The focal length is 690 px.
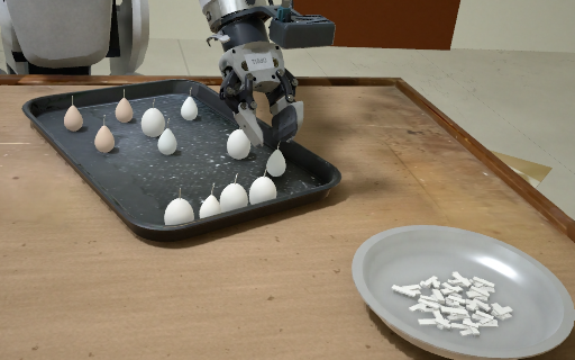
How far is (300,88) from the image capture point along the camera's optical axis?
1.21m

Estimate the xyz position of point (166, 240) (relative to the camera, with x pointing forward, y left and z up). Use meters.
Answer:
(0.727, 0.128, -0.064)

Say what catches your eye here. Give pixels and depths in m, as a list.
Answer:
- white drop candle (277, 160): 0.872 m
- shallow round bowl (410, 260): 0.731 m
- peach drop candle (107, 145): 0.886 m

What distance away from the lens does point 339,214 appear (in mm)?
822

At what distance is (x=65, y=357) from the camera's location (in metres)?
0.56

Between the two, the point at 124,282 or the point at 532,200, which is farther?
the point at 532,200

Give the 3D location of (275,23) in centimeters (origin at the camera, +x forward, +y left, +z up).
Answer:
(73.5, 1.3, 16.8)

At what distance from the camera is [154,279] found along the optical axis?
2.198 feet

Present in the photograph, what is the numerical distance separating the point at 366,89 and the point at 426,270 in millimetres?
578

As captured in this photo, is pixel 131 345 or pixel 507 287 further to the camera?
pixel 507 287

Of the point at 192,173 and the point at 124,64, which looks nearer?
the point at 192,173

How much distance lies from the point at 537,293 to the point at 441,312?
11.0 cm

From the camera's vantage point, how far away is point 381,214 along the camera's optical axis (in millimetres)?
833

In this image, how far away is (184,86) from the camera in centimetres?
110.9

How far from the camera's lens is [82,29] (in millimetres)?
1117

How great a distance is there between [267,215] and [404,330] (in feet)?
0.85

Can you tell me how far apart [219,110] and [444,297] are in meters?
0.51

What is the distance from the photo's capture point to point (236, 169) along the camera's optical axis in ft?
2.93
